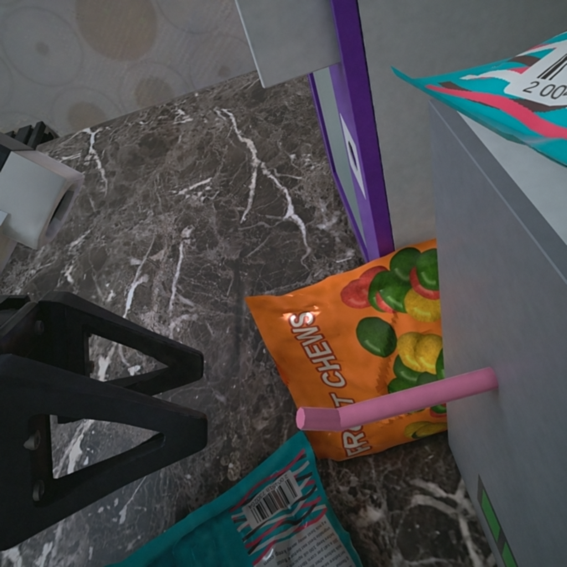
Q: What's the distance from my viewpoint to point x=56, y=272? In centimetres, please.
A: approximately 48.8 cm
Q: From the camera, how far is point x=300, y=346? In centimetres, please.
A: approximately 26.5 cm
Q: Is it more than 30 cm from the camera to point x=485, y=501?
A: nope
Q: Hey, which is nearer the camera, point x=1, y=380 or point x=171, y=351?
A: point x=1, y=380
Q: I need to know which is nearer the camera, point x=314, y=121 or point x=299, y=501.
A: point x=299, y=501
